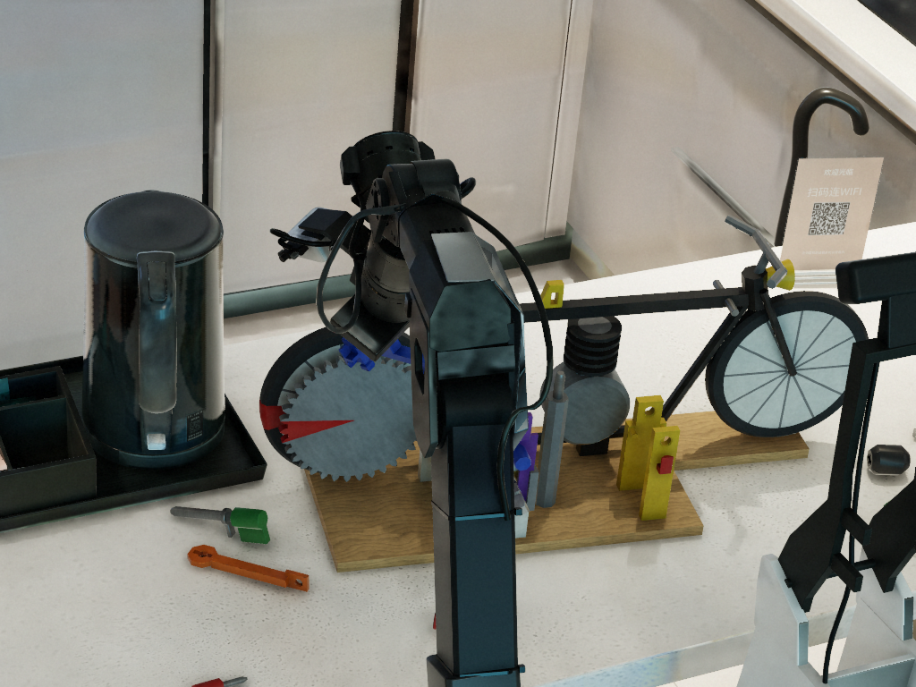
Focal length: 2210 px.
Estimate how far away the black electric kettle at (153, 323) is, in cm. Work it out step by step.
Physical size ≈ 25.9 cm
Edge pixels: (153, 189), (153, 454)
Size in pixels = 454 - 189 = 265 px
Distance = focal length × physical size / size in pixels = 2210 × 25.9 / 265 = 216.0 cm
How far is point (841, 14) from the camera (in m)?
3.24
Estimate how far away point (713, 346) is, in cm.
223.3
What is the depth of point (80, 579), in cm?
206.9
